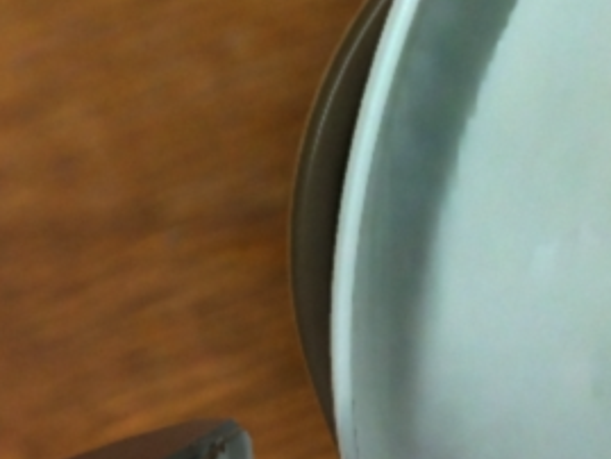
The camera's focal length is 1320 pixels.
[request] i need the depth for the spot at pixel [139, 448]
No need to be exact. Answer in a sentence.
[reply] It's 8cm away.
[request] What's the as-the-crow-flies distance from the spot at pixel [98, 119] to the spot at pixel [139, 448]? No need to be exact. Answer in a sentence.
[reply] That's roughly 7cm.
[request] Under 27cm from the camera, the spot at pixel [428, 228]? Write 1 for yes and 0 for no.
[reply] 1
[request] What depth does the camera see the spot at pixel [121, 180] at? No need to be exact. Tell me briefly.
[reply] 15cm, roughly.
